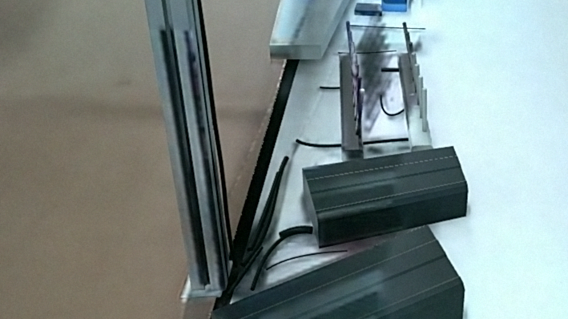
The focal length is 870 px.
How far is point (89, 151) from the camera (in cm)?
137.4
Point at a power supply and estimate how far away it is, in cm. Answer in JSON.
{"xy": [361, 186], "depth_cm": 120.5}
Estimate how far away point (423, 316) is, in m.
1.010
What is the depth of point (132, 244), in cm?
117.8
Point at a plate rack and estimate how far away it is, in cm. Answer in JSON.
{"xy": [351, 123], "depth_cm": 139.5}
